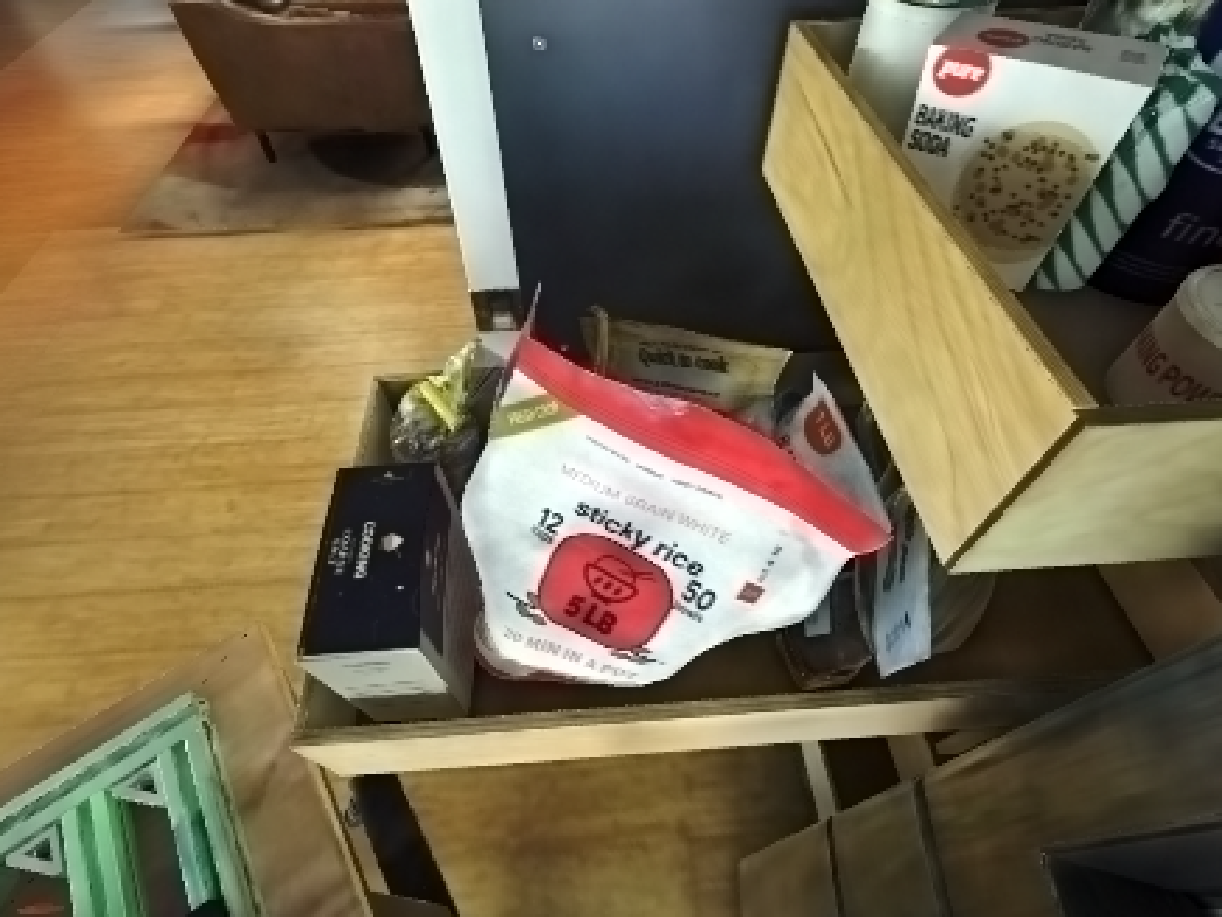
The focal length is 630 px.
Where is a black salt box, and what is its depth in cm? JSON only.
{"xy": [371, 632], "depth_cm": 38.0}
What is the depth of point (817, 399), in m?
0.480
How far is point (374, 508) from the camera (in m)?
0.435
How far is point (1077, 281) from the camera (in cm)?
34.4
